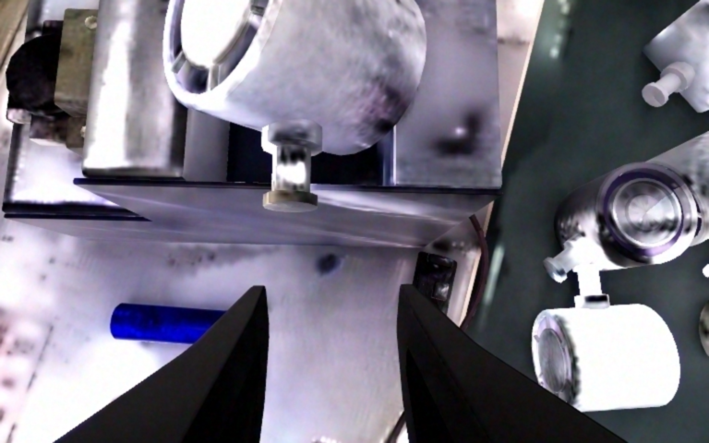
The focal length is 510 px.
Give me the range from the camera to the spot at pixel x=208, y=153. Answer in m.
0.172
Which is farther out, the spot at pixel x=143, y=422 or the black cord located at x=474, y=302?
black cord located at x=474, y=302
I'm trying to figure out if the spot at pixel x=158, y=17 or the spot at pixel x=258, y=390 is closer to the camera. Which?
spot at pixel x=258, y=390
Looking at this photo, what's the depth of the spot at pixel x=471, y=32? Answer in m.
0.158
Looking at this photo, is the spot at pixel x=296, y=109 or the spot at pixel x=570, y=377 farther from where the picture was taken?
spot at pixel x=570, y=377
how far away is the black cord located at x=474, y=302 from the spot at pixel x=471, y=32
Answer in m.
0.159
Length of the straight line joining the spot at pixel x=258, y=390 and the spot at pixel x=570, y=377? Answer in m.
0.201
